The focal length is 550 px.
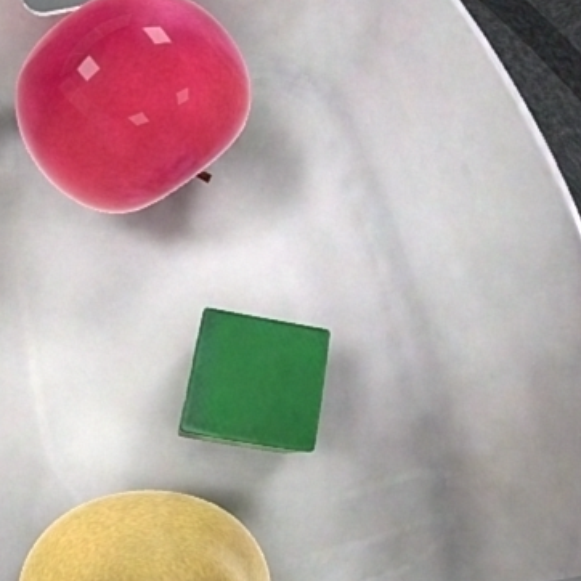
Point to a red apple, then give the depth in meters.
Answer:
(162,97), 0.145 meters

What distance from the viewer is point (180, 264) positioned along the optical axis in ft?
0.682

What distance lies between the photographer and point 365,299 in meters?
0.219

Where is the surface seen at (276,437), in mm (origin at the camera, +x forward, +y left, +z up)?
(154, 3, -42)

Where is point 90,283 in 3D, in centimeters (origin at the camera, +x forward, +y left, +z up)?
(19.8, 7.5, 0.2)

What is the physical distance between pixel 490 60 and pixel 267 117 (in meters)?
0.113

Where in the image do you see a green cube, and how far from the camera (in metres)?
[239,357], 0.160 metres

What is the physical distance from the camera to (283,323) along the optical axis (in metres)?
0.166

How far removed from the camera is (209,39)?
0.510ft

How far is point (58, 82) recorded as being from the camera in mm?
140

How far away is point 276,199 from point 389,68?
0.070 m

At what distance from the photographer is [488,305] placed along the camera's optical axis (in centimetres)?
17.4

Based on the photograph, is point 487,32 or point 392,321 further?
point 487,32

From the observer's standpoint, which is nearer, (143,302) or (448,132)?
(448,132)

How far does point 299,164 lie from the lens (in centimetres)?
23.3

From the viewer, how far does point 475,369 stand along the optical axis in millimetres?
184

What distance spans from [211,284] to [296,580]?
0.114m

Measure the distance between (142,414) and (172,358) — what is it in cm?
2.3
